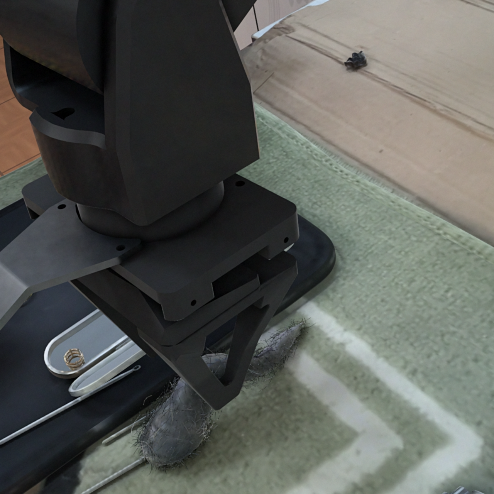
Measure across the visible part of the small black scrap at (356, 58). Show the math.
Actual span ~ 1.6 cm
Opposite edges: (344, 62), (365, 56)
Apparent span = sqrt((365 - 344)**2 + (62 - 56)**2) = 22 px
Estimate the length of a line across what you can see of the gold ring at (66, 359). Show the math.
Actual span ~ 1.1 cm
Opposite edges: (69, 348), (78, 367)
Apparent span = sqrt((78 - 69)**2 + (367 - 348)**2) = 21 px
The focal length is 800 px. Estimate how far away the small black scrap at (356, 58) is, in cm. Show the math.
Depth = focal length * actual span / apparent span = 800 * 1.6 / 22 = 58.2 cm
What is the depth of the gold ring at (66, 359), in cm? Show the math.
Depth = focal length * actual span / apparent span = 800 * 1.1 / 21 = 41.9 cm
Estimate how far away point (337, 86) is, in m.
0.584
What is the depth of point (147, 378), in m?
0.419
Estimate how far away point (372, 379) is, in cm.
40.2
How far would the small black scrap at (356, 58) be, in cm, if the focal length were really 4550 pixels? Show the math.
Depth = focal length * actual span / apparent span = 4550 * 1.6 / 22 = 330.9 cm
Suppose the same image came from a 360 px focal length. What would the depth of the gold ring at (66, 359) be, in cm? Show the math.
Depth = focal length * actual span / apparent span = 360 * 1.1 / 21 = 18.9 cm
